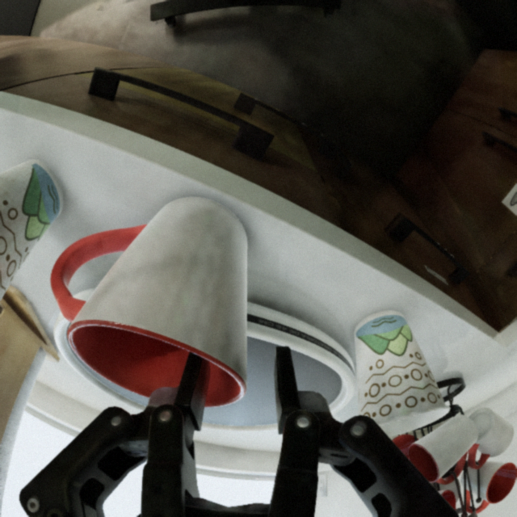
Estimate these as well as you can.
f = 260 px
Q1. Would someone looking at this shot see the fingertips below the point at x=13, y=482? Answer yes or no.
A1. No.

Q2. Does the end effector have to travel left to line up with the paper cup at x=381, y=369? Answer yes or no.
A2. No.

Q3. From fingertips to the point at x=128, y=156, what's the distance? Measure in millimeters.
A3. 143 millimeters.

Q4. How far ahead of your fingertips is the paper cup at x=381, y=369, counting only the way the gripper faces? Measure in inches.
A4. 1.7 inches.

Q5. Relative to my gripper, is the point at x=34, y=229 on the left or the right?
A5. Left.

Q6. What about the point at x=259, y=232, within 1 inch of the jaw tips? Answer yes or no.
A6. No.

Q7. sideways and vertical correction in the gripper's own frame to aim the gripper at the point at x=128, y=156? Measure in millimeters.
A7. 77 millimeters left, then 99 millimeters up.

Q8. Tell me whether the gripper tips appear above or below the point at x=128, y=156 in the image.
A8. Below.

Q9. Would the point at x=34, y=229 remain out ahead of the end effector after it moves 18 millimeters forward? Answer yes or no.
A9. Yes.

